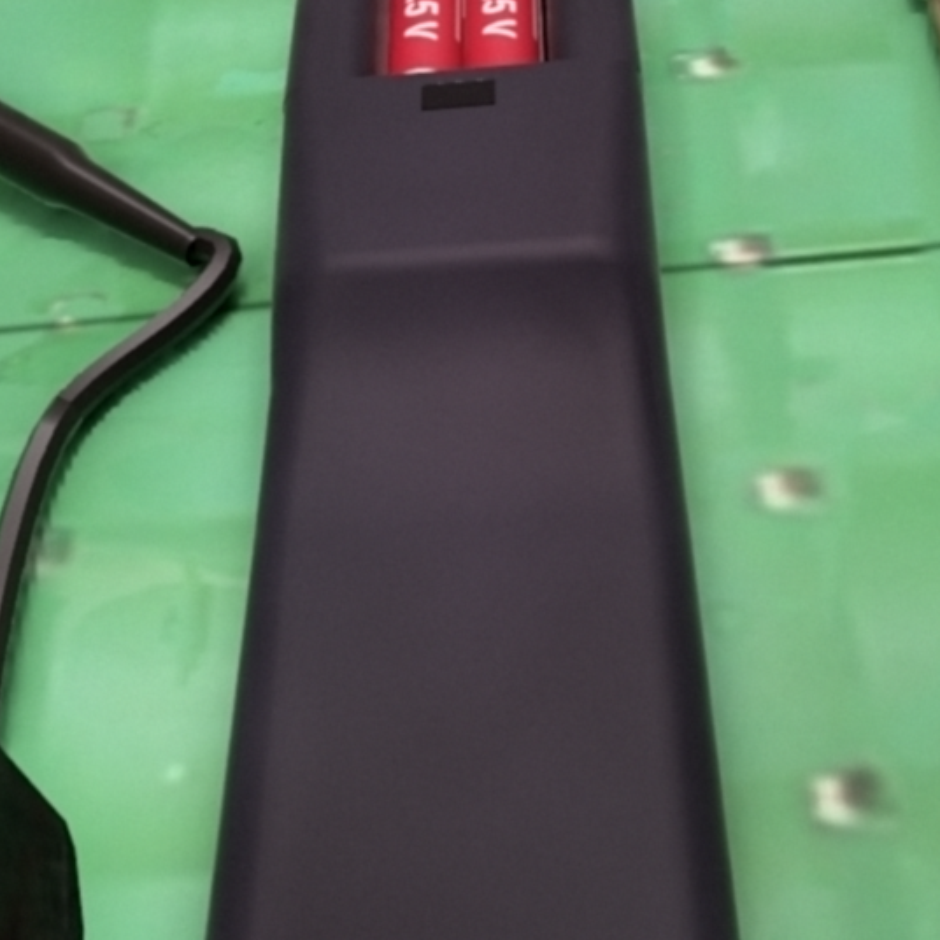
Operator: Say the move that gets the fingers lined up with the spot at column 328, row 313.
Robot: 0.9 in to the left / 0.5 in up
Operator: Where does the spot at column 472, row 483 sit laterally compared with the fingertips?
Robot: 0.3 in to the left
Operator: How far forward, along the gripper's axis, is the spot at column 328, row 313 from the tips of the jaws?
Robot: 3.2 in
